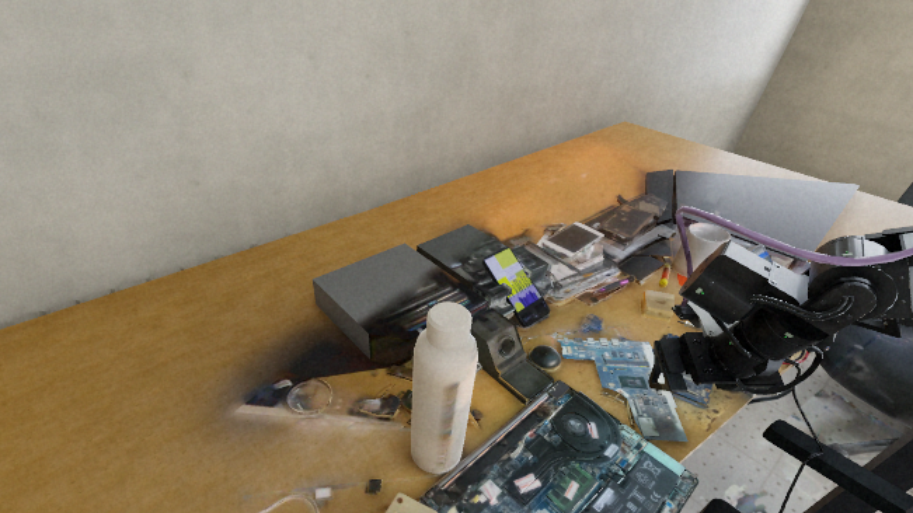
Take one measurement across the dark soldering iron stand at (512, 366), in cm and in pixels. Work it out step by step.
Actual span ≈ 16.8 cm
Endpoints: (477, 315), (534, 397)
Apparent span = √((534 - 477)² + (397 - 315)²) = 100 px
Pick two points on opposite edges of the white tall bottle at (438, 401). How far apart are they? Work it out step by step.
Actual span ≈ 6.9 cm
Endpoints: (412, 399), (469, 405)
Apparent span = √((469 - 412)² + (405 - 399)²) = 57 px
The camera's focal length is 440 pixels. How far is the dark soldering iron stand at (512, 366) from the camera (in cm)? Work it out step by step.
Distance from the camera = focal length × actual span / apparent span = 440 × 16.8 / 100 = 73.9 cm
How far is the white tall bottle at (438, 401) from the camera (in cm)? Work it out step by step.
Distance from the camera = focal length × actual span / apparent span = 440 × 6.9 / 57 = 53.3 cm
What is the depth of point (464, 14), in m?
1.098
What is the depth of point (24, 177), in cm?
71.9
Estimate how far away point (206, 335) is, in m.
0.792
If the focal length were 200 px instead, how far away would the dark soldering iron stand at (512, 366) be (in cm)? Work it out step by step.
Distance from the camera = focal length × actual span / apparent span = 200 × 16.8 / 100 = 33.6 cm
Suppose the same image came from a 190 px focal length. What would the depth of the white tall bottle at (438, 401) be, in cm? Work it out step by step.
Distance from the camera = focal length × actual span / apparent span = 190 × 6.9 / 57 = 23.0 cm
